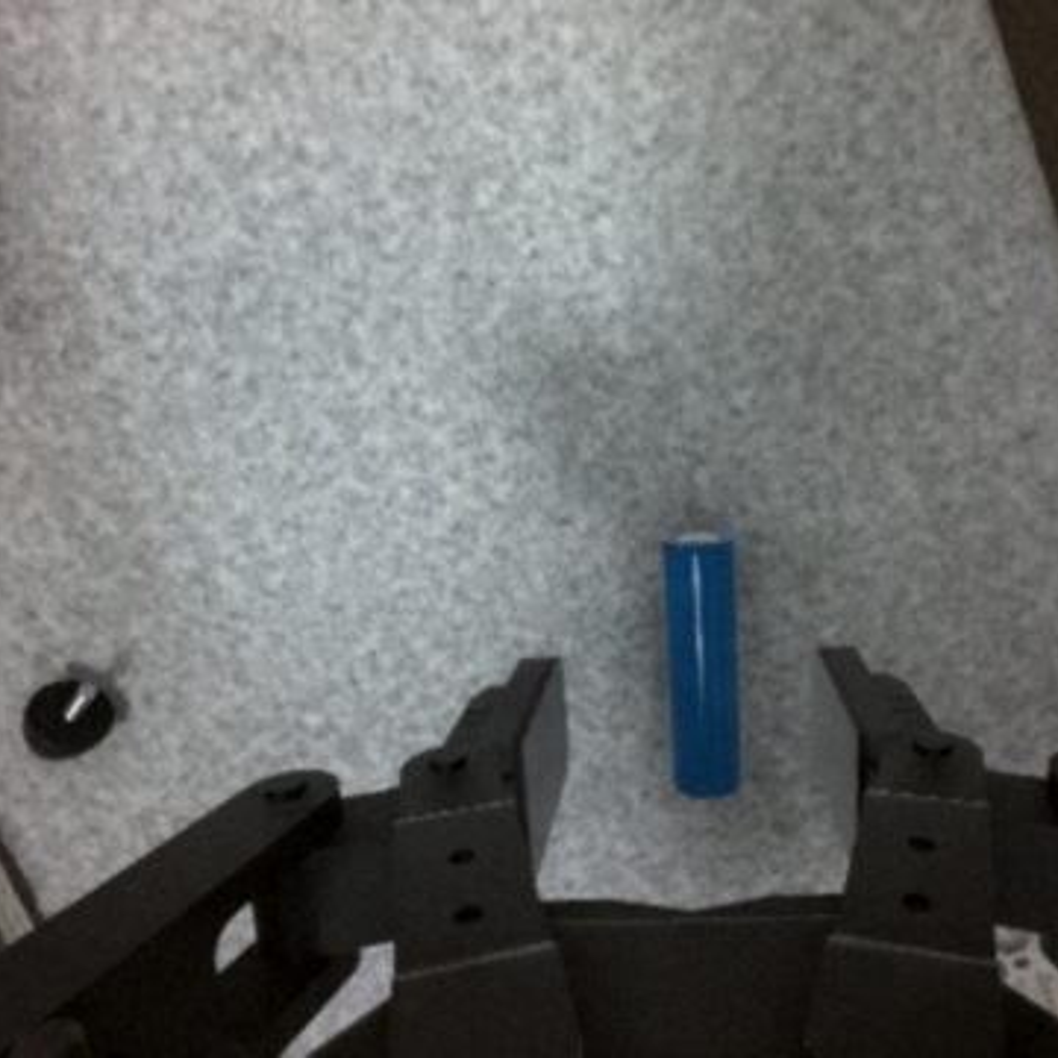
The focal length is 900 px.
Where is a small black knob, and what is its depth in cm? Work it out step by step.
Position in the image: (74, 724)
Opposite edges: (67, 679), (67, 761)
Apparent size = 761 − 679 = 82 px
Actual size ≈ 2.1 cm
Distance from the camera = focal length × actual size / apparent size = 900 × 2.1 / 82 = 23.0 cm
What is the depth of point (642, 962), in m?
0.077
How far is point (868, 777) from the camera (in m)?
0.120
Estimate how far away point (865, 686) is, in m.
0.134
